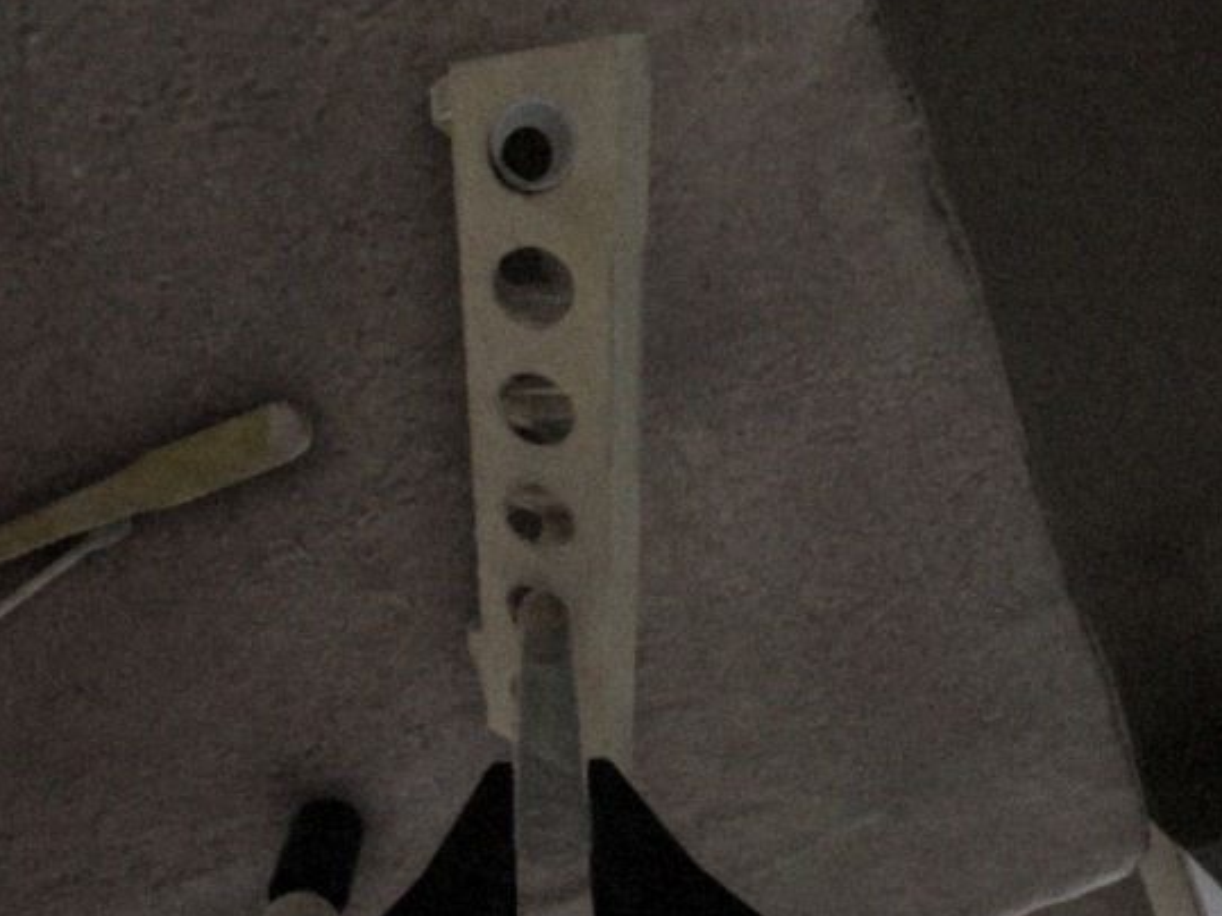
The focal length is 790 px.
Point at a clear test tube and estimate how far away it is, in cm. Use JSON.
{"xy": [545, 753], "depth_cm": 11.4}
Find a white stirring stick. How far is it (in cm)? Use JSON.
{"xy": [112, 529], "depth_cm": 19.8}
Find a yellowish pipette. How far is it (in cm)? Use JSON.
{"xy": [218, 463], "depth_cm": 18.0}
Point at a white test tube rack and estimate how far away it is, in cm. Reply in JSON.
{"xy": [574, 325], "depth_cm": 13.1}
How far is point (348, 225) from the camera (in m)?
0.176
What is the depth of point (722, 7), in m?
0.162
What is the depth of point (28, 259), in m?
0.176
